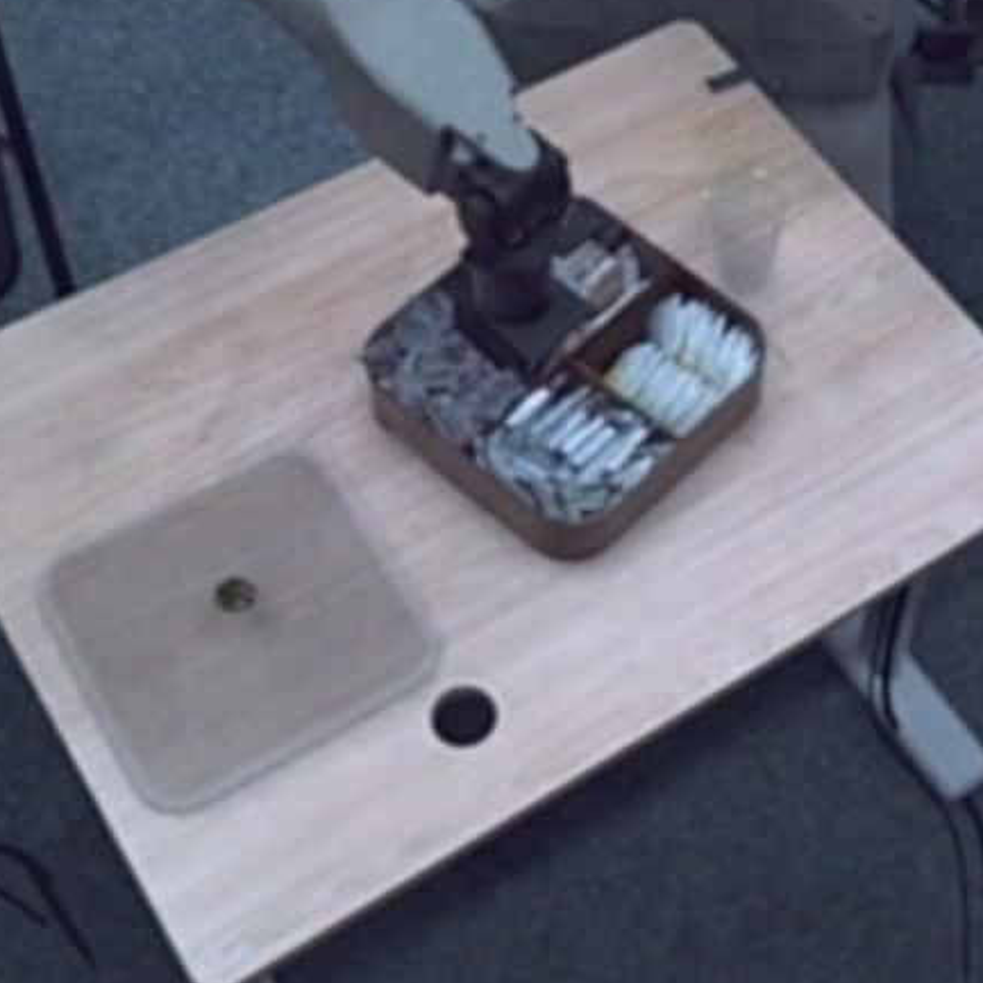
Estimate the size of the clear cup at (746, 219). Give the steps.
Real size ≈ 10.4 cm
Edges: (746, 173), (746, 292)
Size in the image = 292 − 173 = 119 px
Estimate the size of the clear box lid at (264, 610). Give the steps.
Real size ≈ 24.4 cm
Edges: (88, 703), (385, 547)
Size in the image = √((385 − 88)² + (703 − 547)²) = 335 px
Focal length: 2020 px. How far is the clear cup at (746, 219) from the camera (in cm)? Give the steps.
Distance from the camera = focal length × real size / size in the image = 2020 × 10.4 / 119 = 176.5 cm
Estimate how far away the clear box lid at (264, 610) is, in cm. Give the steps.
Distance from the camera = focal length × real size / size in the image = 2020 × 24.4 / 335 = 147.1 cm
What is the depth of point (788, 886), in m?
2.07
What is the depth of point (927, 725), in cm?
214.6
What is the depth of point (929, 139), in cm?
269.3
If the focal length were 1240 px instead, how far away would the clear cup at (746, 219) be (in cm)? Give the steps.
Distance from the camera = focal length × real size / size in the image = 1240 × 10.4 / 119 = 108.4 cm
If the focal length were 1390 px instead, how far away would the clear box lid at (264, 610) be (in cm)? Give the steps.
Distance from the camera = focal length × real size / size in the image = 1390 × 24.4 / 335 = 101.2 cm
